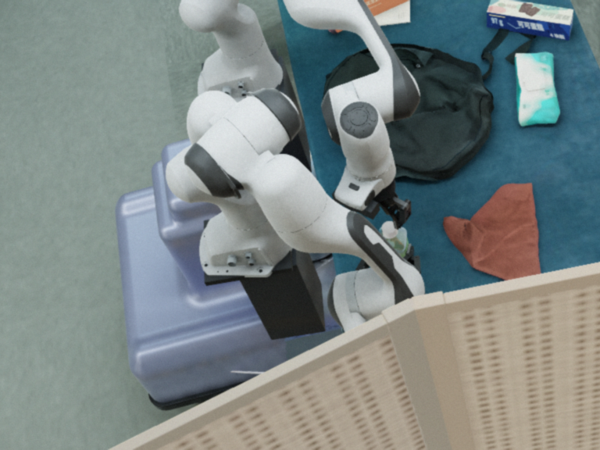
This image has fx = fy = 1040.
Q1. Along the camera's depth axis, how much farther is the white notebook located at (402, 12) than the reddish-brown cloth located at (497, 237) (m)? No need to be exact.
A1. The gap is 0.4 meters.

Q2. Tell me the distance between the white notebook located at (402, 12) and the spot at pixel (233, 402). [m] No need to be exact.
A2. ~1.8 meters

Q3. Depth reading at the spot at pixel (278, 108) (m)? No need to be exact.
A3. I'd estimate 1.7 meters.

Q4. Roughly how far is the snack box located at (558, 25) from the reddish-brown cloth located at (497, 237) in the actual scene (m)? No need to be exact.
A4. Close to 0.6 meters.

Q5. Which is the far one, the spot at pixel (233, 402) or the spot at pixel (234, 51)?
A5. My answer is the spot at pixel (234, 51).

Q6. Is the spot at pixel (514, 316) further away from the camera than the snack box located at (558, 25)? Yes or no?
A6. no

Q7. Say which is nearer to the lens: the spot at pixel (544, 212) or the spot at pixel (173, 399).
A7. The spot at pixel (544, 212) is nearer the lens.

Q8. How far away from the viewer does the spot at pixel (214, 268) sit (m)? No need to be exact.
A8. 2.4 meters, roughly.

